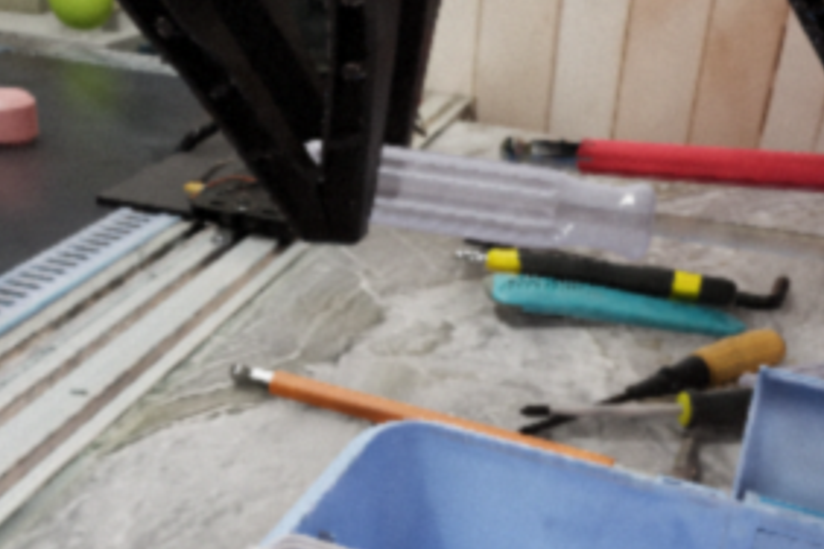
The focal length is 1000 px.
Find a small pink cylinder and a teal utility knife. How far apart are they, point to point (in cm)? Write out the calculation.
Small pink cylinder: at (13, 115), depth ≈ 71.6 cm
Teal utility knife: at (527, 287), depth ≈ 54.1 cm
Difference in the image plane ≈ 38.5 cm
Depth difference = 71.6 − 54.1 = 17.5 cm
Straight-line distance = √(difference in the image plane² + depth difference²) = √(38.5² + 17.5²) = 42.3 cm
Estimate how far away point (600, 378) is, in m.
0.49
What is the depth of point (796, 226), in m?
0.72
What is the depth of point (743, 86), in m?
0.92
